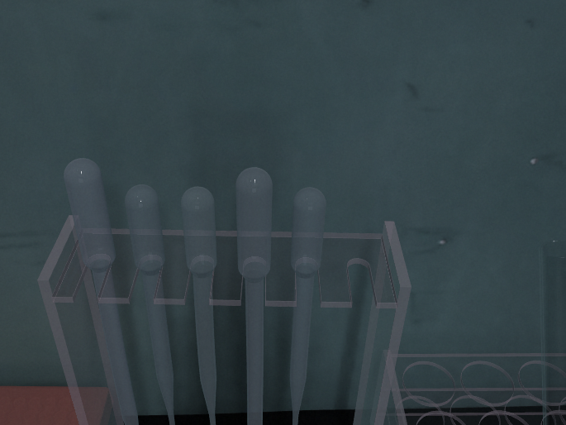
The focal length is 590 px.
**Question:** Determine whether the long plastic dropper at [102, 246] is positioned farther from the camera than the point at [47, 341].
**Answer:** no

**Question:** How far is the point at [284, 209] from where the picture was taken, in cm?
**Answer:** 30.9 cm.

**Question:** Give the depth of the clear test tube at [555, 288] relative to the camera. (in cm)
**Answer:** Close to 28.7 cm.

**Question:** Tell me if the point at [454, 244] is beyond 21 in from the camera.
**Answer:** no

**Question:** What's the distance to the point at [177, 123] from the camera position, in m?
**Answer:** I'd estimate 0.275 m.

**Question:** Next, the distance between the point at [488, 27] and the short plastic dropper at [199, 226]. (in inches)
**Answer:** Straight line: 5.9 in.

